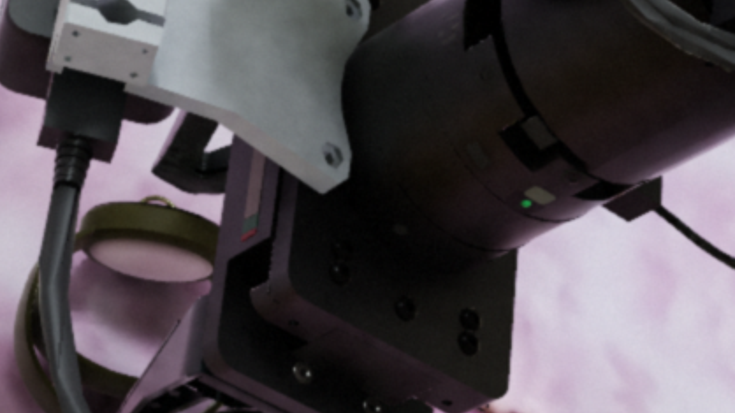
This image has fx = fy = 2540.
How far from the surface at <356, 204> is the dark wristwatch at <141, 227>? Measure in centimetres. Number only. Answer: 10.8
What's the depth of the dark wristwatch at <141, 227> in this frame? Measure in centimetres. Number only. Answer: 64.7
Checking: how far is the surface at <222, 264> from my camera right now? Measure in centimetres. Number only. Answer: 55.4
